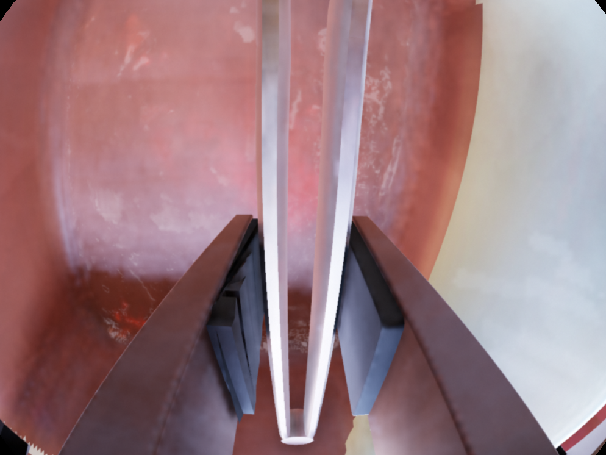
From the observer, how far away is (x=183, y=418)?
0.68 inches

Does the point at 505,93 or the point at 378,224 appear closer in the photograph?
the point at 505,93

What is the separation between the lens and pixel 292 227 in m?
0.141

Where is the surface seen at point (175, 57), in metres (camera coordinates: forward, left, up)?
(0.095, 0.063, 0.084)

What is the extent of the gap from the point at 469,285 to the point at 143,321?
201mm

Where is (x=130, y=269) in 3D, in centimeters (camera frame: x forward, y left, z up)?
(13.4, 10.9, -2.7)

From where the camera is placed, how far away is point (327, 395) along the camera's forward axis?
14.5 cm

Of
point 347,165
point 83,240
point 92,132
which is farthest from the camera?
point 83,240

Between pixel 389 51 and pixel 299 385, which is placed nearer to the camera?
pixel 389 51

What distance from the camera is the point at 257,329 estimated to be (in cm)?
5.0

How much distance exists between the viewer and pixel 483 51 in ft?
0.248

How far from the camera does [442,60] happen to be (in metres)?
0.101

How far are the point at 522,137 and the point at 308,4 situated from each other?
11.7 cm

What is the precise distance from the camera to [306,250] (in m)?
0.148

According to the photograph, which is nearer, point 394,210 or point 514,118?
point 514,118

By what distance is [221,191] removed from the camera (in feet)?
0.415

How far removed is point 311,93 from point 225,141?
0.049 metres

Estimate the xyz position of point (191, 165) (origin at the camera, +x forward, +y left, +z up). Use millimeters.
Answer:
(119, 57, 32)

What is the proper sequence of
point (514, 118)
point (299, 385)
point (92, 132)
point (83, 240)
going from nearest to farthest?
point (514, 118) < point (92, 132) < point (83, 240) < point (299, 385)

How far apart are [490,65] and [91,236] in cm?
23.3

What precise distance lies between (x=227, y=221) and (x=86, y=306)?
0.437 ft

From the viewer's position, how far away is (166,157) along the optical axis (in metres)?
0.114

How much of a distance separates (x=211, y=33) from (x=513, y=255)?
0.540 ft
